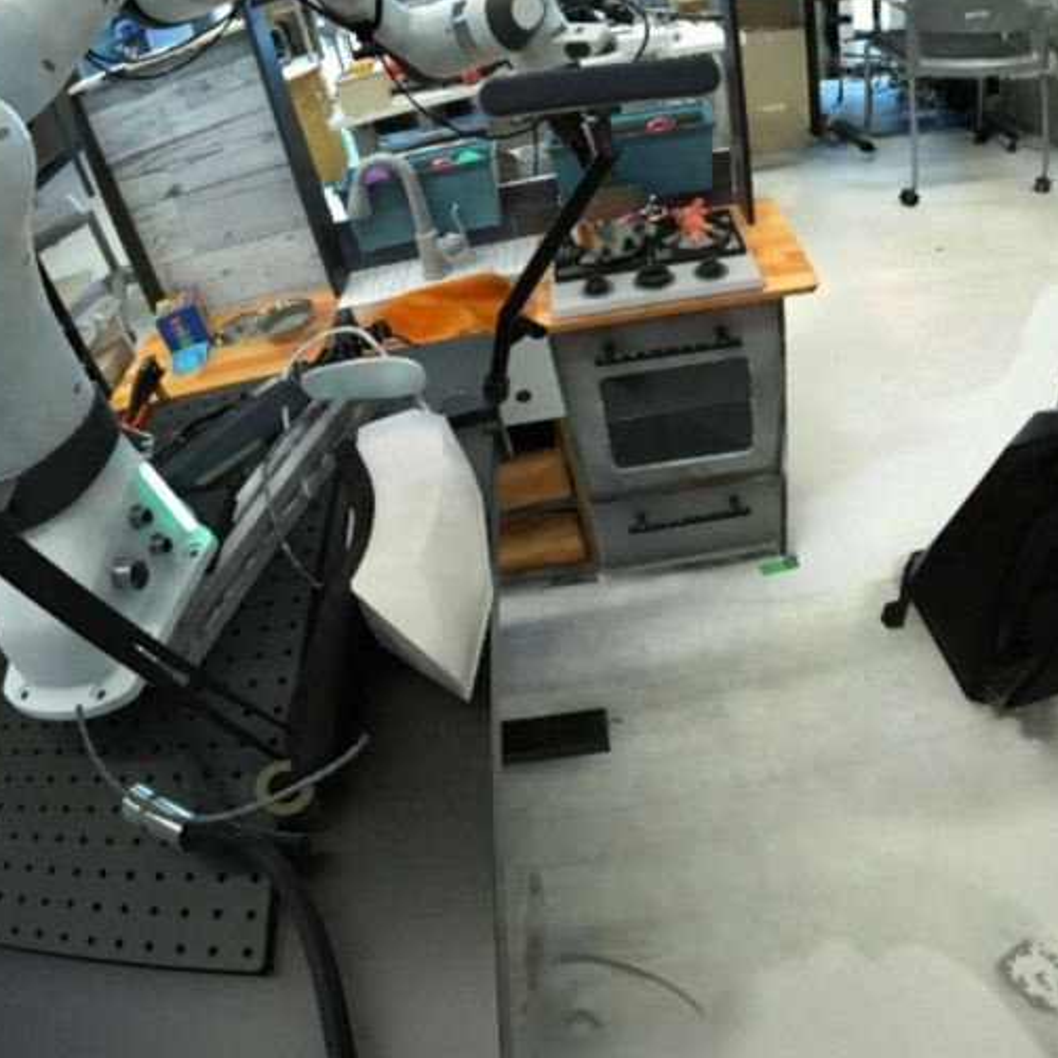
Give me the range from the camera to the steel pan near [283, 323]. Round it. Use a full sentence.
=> The estimated depth of the steel pan near [283, 323] from the camera is 1.2 meters.
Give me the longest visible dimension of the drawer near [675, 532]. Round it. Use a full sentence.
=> Based on the photo, the length of the drawer near [675, 532] is estimated at 0.3 meters.
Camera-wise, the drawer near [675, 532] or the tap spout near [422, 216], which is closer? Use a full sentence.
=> Between the tap spout near [422, 216] and the drawer near [675, 532], the nearer to the camera turns out to be the tap spout.
